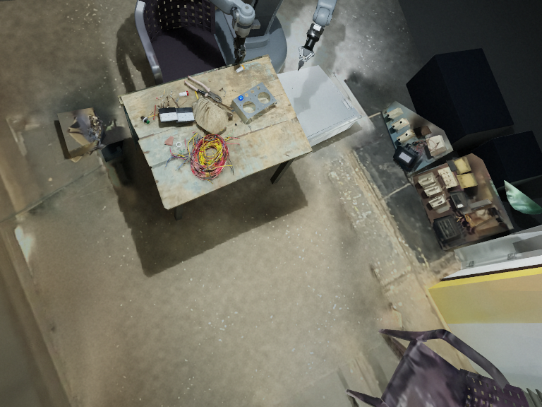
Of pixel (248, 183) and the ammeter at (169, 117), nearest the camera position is the ammeter at (169, 117).
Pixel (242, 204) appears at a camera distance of 9.9 feet.
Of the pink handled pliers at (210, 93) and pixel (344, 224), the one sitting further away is pixel (344, 224).
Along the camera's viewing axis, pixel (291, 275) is 9.7 feet out.
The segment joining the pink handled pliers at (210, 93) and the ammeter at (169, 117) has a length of 0.9 feet.
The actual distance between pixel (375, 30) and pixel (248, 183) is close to 5.9 feet.
